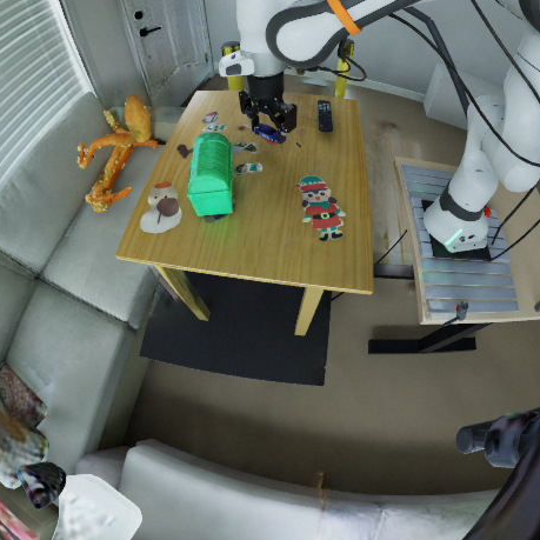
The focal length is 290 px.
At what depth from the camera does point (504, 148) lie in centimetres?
38.8

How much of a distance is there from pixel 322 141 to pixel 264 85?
0.234 metres

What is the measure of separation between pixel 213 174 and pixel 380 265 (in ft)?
4.139

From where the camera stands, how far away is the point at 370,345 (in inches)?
52.70

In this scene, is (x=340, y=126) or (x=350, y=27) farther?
(x=340, y=126)

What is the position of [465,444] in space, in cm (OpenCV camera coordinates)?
(13.9, 12.8, 15.0)

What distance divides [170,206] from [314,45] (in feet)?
1.372

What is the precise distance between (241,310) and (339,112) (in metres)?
0.717

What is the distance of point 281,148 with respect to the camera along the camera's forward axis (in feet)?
2.105

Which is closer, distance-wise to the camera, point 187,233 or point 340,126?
point 187,233

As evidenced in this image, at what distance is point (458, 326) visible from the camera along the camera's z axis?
0.967 meters

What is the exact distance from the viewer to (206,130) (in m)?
0.683

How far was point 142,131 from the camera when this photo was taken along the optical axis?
52.46 inches

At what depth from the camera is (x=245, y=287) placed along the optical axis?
3.461 feet

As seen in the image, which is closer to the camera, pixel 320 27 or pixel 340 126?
pixel 320 27

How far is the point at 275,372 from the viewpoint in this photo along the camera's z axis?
923 mm

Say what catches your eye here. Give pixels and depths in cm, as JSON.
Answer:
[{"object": "green treasure chest", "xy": [211, 175], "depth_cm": 46.7}, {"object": "orange octopus", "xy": [138, 112], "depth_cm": 125.7}]

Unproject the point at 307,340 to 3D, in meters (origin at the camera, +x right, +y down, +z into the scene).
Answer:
(0.128, 0.241, 0.967)
